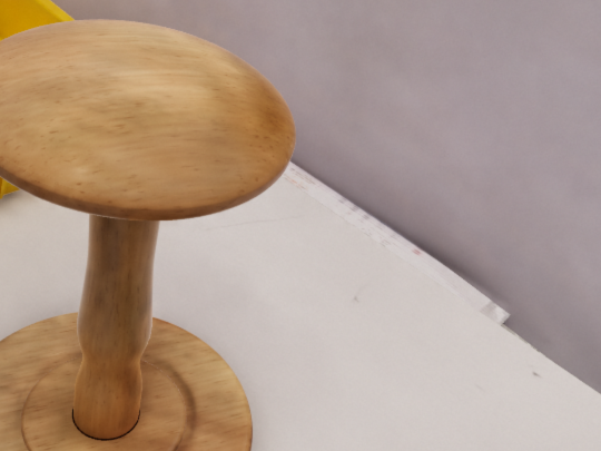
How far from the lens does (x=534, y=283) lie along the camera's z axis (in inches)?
22.23

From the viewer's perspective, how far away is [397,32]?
558 millimetres

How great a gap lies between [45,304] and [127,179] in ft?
0.88

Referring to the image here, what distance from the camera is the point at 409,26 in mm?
550

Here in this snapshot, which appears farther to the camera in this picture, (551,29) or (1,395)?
(551,29)

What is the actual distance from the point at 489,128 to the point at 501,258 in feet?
0.33

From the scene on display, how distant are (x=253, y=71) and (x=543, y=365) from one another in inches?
13.24

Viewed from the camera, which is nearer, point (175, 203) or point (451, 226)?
point (175, 203)

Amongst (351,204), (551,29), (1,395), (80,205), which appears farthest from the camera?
(351,204)

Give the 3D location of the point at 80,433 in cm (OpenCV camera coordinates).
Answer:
(-11.1, 10.5, 39.5)

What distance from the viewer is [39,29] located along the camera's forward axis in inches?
11.81

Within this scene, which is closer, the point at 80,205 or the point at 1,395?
the point at 80,205

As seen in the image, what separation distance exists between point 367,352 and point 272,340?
6.4 centimetres

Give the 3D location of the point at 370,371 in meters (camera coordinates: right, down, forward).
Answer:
(0.045, 0.094, 0.502)

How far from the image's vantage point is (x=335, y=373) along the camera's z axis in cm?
49.4

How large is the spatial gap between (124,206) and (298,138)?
1.414ft

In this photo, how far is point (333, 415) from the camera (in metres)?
0.47

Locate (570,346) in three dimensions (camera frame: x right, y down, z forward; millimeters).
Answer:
(198, 89, 563)

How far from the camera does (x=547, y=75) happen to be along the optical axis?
496 mm

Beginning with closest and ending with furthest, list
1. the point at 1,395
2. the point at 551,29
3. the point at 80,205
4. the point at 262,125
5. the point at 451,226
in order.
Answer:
the point at 80,205 → the point at 262,125 → the point at 1,395 → the point at 551,29 → the point at 451,226

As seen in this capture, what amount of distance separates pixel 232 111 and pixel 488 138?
1.015 ft

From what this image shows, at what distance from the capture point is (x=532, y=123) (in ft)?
1.69

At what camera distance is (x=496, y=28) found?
0.51 meters
